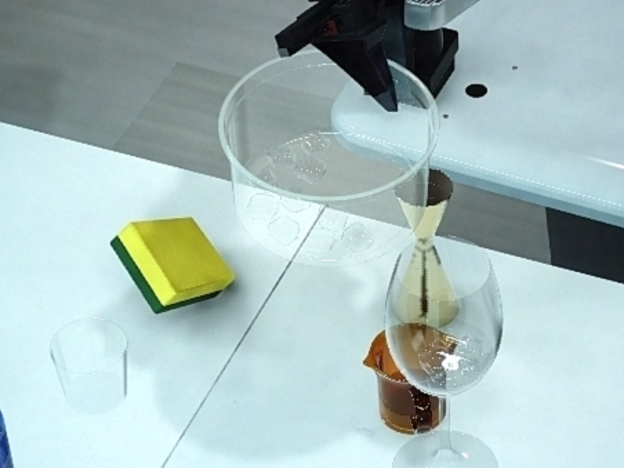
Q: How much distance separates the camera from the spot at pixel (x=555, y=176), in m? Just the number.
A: 1.80
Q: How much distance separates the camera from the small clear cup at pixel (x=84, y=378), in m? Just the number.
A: 1.59
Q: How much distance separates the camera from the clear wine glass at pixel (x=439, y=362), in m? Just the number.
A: 1.43
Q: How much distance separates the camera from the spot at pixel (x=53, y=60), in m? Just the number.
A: 3.16
